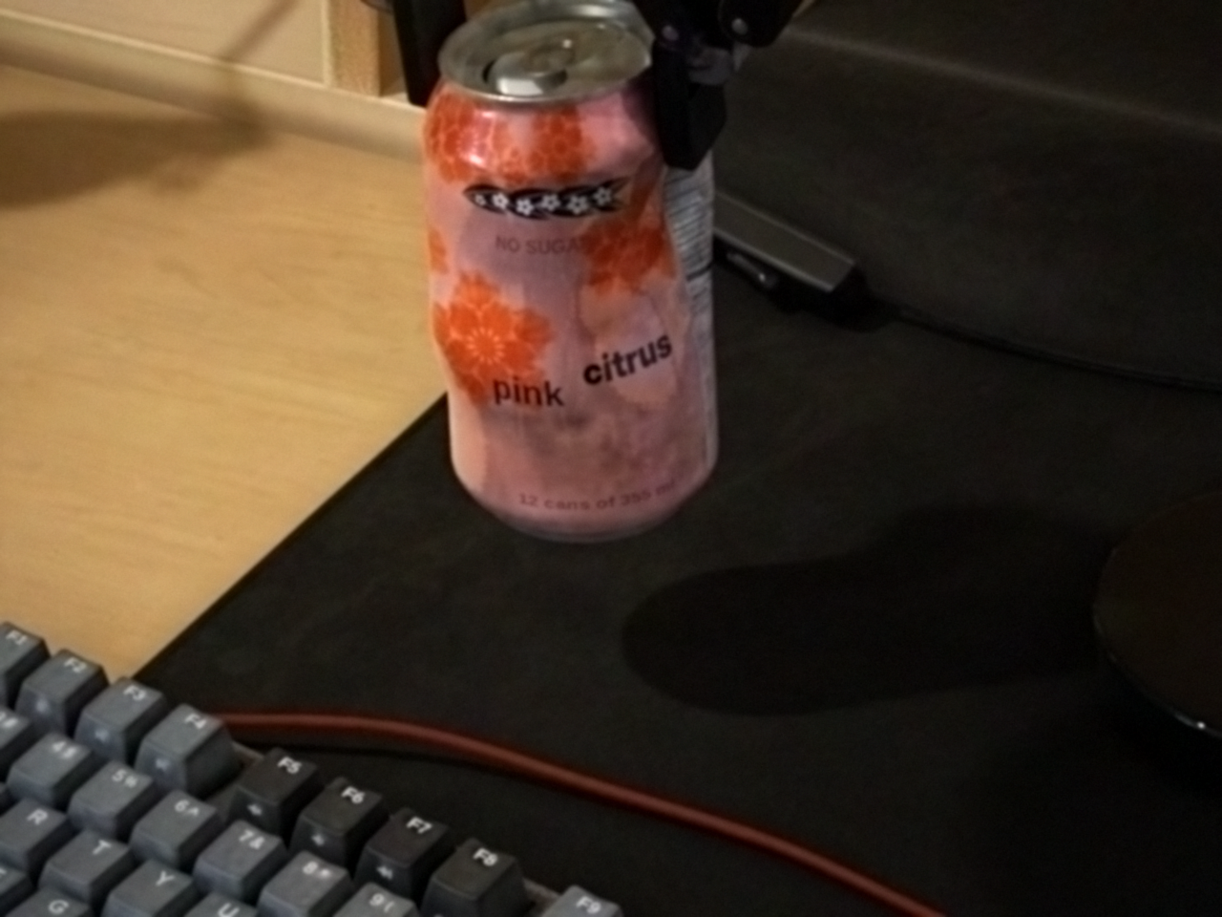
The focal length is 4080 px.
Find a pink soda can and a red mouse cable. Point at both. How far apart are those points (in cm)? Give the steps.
Pink soda can: pixel (565, 445), depth ≈ 96.3 cm
Red mouse cable: pixel (817, 863), depth ≈ 95.9 cm
Gap in the image plane ≈ 11.5 cm
Depth gap = 96.3 - 95.9 = 0.4 cm
Total distance = sqrt(gap in the image plane^2 + depth gap^2) = sqrt(11.5^2 + 0.4^2) = 11.5 cm
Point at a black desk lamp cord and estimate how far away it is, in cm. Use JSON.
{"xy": [923, 313], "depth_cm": 116.3}
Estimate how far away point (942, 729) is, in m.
1.010
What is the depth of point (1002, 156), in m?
1.200
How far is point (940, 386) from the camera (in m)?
1.146
